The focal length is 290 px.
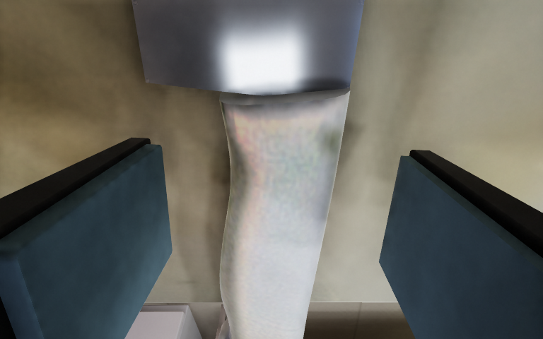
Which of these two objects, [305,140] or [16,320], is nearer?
[16,320]

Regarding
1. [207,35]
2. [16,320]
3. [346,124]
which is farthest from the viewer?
[346,124]

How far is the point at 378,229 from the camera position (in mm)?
94

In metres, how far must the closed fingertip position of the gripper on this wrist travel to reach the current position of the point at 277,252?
0.01

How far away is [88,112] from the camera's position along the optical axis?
0.07m

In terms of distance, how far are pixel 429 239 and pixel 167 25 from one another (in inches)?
2.31

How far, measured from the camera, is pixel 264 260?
0.245 feet

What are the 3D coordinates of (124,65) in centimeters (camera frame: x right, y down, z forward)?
(-3.3, -2.3, 6.6)

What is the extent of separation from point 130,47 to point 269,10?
0.108 feet

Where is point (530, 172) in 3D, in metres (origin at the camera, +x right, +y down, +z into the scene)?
(0.071, 0.001, 0.080)

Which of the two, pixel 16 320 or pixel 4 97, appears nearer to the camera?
pixel 16 320

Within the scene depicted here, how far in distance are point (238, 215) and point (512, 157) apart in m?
0.07

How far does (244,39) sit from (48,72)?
0.159 feet

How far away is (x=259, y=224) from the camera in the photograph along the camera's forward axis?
0.07 metres

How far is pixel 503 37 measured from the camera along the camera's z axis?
0.06 meters

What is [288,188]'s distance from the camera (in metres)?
0.06

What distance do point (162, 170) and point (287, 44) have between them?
37mm

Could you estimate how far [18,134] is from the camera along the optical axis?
0.08m

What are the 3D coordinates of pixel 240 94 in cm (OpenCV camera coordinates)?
(-0.6, -1.5, 5.9)

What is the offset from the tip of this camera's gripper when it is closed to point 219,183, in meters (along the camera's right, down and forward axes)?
(-0.016, -0.005, 0.016)

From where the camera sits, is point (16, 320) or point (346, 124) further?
point (346, 124)

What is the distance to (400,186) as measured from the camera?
0.205 feet

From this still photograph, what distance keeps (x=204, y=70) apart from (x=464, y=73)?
56mm

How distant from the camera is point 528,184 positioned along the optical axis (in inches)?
3.24

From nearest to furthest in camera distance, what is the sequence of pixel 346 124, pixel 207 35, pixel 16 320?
pixel 16 320 → pixel 207 35 → pixel 346 124

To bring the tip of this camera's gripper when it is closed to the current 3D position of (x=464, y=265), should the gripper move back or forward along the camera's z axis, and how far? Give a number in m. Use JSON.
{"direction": "back", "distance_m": 0.028}

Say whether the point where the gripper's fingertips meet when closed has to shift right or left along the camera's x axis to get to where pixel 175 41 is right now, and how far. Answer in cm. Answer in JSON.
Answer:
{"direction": "left", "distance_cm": 1.8}
